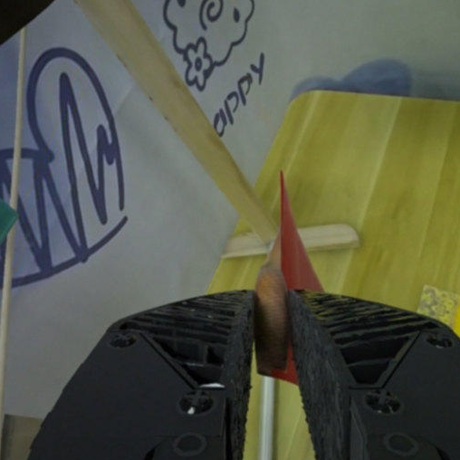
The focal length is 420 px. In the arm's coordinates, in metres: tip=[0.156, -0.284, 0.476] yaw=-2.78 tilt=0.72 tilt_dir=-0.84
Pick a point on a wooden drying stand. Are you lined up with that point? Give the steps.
Wooden drying stand: pixel (134, 49)
Spot straight below the gripper: (375, 415)
Offset right in the picture ≈ -0.104 m
Offset up in the picture ≈ 0.198 m
Picture right, in the arm's axes = (cos(yaw), sin(yaw)) = (cos(-2.78), sin(-2.78)) = (-0.935, -0.354)
Picture up, in the arm's axes = (-sin(yaw), cos(yaw)) = (0.354, -0.935)
Move = offset right × picture right + offset up × picture up = -0.104 × (-0.935, -0.354) + 0.198 × (0.354, -0.935) = (0.167, -0.148) m
New position = tip + move = (0.156, -0.284) + (0.167, -0.148) = (0.323, -0.432) m
Length of the move = √(0.167² + (-0.148)²) = 0.223 m
Lined up (within 0.02 m)? 0.223 ≥ 0.02, so no
